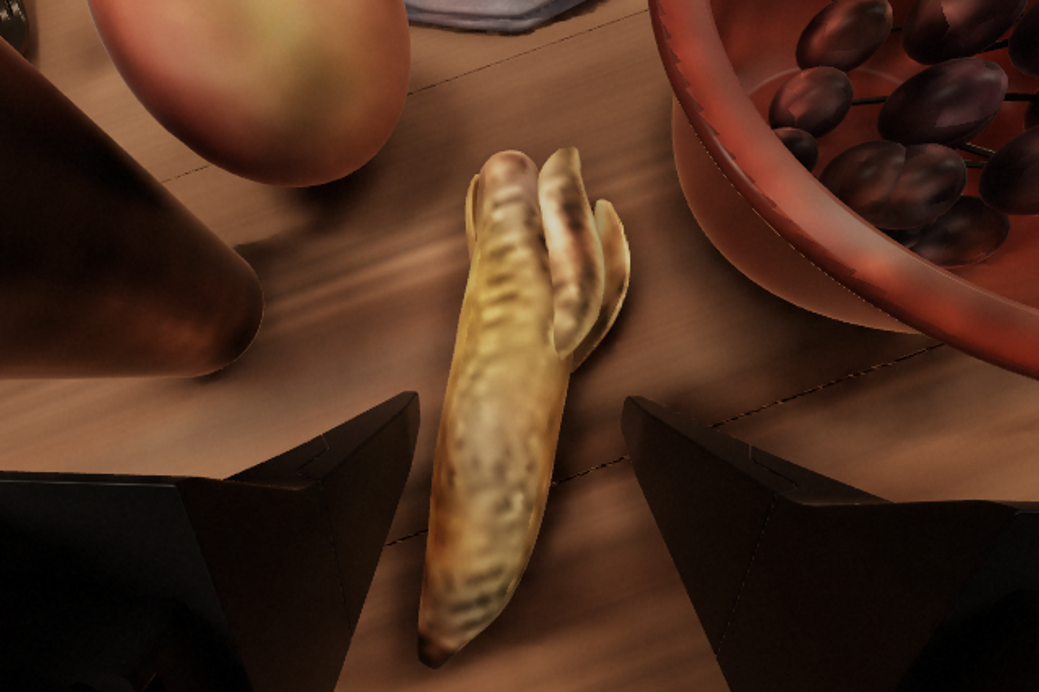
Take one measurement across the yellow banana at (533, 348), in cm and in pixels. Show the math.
Actual size: about 12.7 cm
Opposite edges: (501, 610), (558, 149)
Size in the image = sqrt((558 - 501)^2 + (610 - 149)^2) = 465 px
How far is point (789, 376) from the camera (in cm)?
12.1
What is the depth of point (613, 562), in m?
0.115
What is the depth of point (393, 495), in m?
0.088
